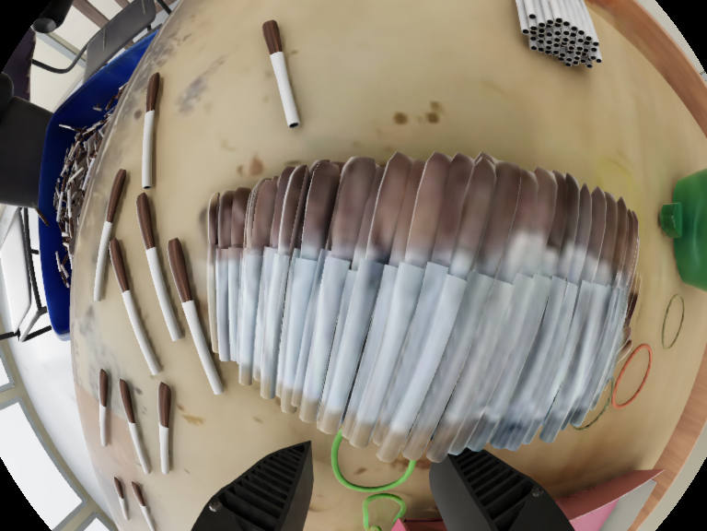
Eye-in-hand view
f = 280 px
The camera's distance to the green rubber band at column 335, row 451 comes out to 10 centimeters.
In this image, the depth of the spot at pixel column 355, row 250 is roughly 6 centimeters.
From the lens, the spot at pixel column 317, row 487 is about 10 centimeters away.
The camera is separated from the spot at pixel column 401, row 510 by 10 centimeters.
